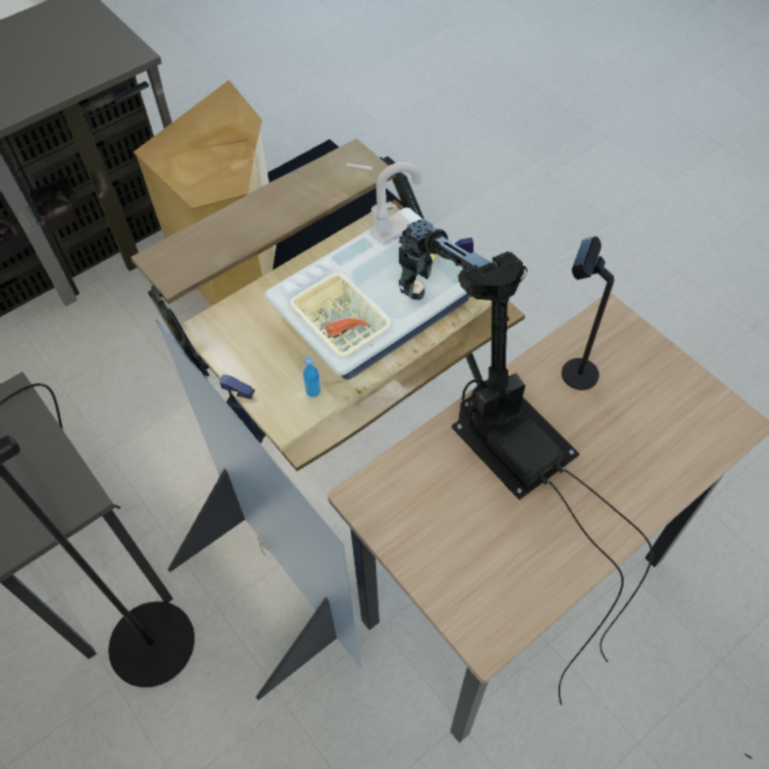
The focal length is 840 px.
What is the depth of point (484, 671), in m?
1.399
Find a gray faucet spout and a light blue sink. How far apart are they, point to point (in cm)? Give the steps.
Gray faucet spout: at (410, 167), depth ≈ 166.0 cm
Light blue sink: at (364, 273), depth ≈ 178.0 cm
Offset in the image plane ≈ 21.6 cm
Depth offset = 178.0 − 166.0 = 12.0 cm
Straight-line distance = √(offset in the image plane² + depth offset²) = √(21.6² + 12.0²) = 24.7 cm
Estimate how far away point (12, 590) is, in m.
1.705
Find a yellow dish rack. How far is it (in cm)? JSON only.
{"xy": [327, 287], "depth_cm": 173.2}
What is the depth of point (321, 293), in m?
1.706
